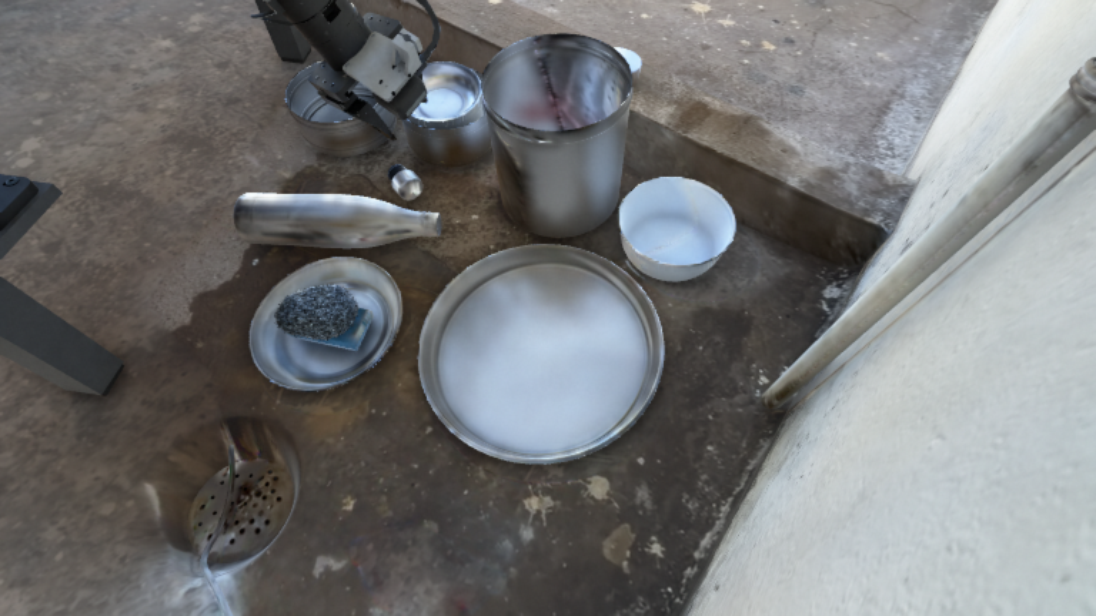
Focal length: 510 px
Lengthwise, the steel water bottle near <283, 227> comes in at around 253 millimeters.
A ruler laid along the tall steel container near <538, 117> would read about 247 millimeters.
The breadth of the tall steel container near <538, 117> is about 158 millimeters.
